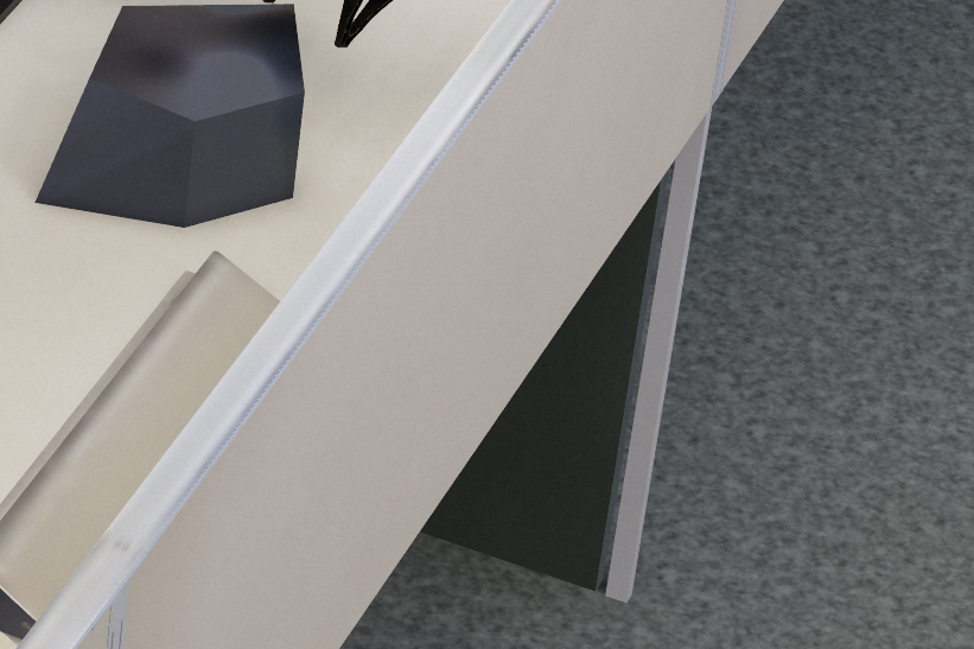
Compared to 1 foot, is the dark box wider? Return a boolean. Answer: false
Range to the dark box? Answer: 15.4 feet
